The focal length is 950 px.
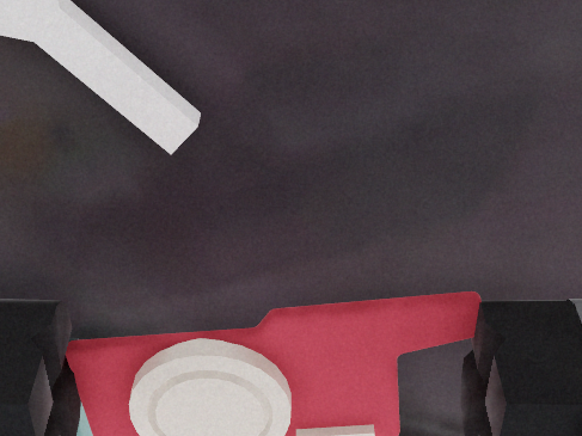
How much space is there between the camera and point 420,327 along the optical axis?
0.330 ft

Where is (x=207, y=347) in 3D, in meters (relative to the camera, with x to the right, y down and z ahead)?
(-0.009, 0.014, 0.101)

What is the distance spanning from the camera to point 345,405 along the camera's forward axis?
10.7 cm

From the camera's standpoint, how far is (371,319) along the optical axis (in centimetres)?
10.0

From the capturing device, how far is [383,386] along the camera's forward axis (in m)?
0.106

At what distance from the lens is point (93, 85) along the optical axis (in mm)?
106

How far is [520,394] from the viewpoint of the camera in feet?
0.286

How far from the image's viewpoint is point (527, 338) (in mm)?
93

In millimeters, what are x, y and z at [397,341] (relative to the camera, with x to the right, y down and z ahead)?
(11, 13, 102)

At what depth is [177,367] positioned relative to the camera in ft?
0.330

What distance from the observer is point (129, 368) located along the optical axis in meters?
0.104

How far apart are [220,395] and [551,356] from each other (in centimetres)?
3.5

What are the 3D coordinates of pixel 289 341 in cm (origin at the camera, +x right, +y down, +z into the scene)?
(0.0, 1.3, 10.2)
